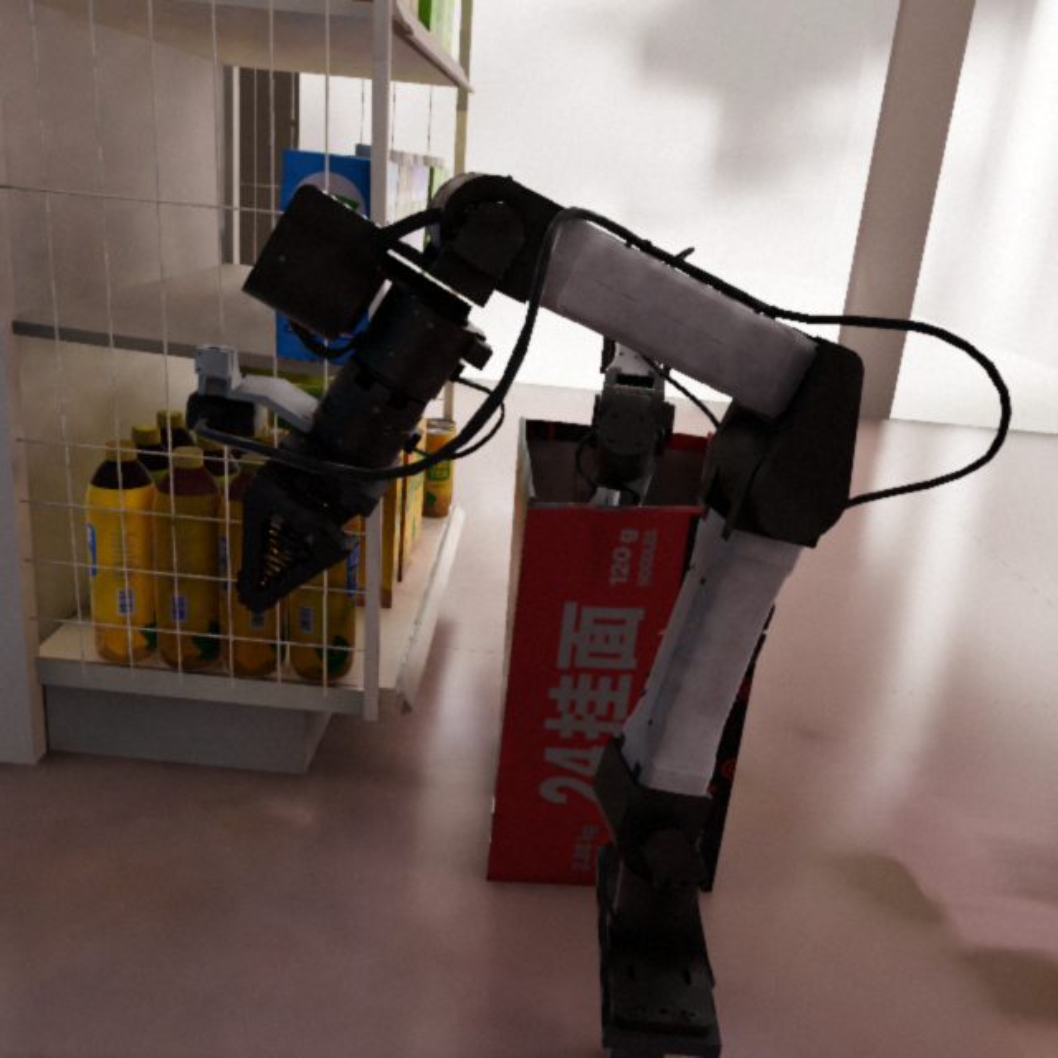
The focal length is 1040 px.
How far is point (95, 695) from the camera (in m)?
1.180
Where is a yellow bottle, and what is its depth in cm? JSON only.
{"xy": [202, 552], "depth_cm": 110.6}
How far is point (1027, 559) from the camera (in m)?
2.220
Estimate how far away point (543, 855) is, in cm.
104.6
